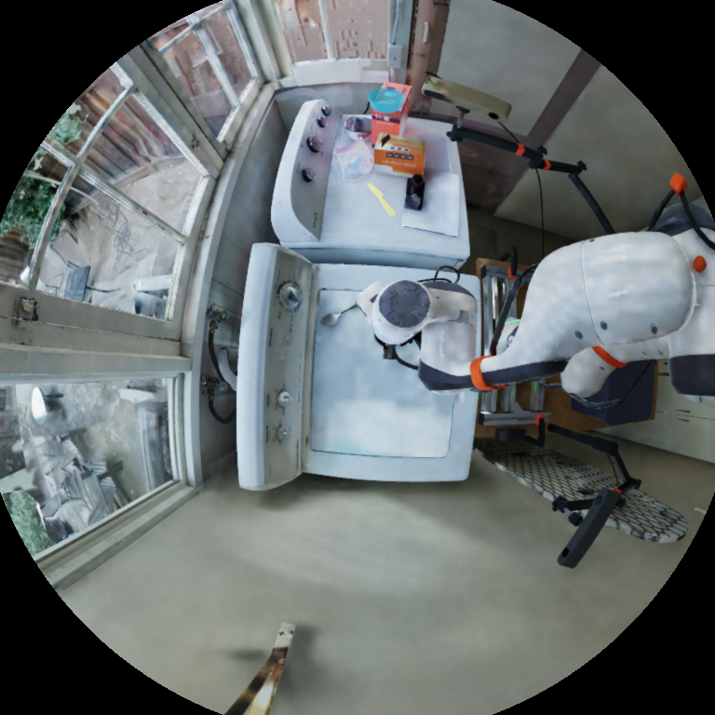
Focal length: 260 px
Q1. The black holder at pixel (417, 188) is how far from the camera, in millimeters? Number only.
A1. 778

Q2. How far into the scene is the blue bowl at pixel (376, 98), counting from the camera, in millimeters? Number only.
A2. 582

Q3. 460 mm — is the orange box at pixel (389, 161) closer than that to the camera?
A3. no

Q4. What's the camera's distance to the casement window at pixel (217, 114), in millimeters? Number only.
A4. 525

Q5. Along the viewing direction, how far away is the clear plastic bag at pixel (353, 154), in millimeters? Number only.
A5. 711

